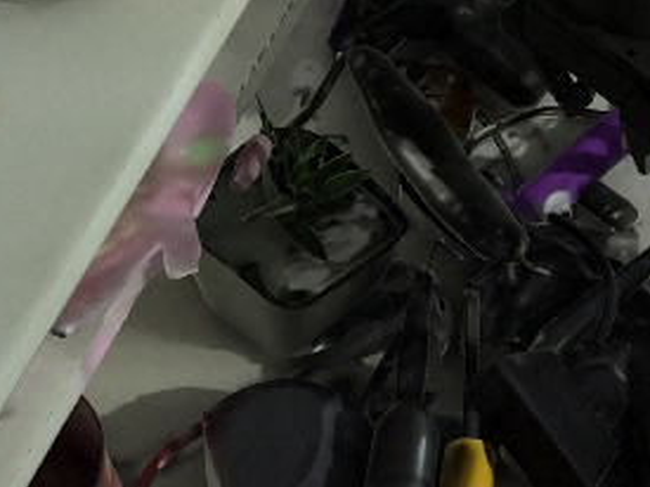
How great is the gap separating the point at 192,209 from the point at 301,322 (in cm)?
10.8

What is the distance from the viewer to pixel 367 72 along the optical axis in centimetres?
74.1

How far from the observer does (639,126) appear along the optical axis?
2.100 feet

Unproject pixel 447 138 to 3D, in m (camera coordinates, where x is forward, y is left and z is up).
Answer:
(0.718, -0.052, 0.044)

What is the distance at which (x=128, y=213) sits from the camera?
54.1 centimetres

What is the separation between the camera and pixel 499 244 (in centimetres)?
67.1

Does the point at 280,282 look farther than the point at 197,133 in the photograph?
Yes

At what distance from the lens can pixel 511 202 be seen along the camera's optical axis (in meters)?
0.72

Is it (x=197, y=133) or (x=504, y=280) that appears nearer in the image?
(x=197, y=133)

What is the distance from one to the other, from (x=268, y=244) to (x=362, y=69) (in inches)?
5.09

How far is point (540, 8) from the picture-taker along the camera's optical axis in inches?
25.36

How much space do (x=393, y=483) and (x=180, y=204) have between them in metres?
0.13

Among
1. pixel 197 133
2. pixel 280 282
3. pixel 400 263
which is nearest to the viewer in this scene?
pixel 197 133

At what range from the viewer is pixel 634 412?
2.096ft

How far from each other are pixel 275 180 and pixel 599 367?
0.14 meters

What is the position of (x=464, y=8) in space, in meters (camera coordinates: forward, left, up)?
(0.773, -0.064, 0.107)

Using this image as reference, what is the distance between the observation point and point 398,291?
671mm

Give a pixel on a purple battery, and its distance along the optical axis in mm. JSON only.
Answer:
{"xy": [542, 197], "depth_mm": 709}
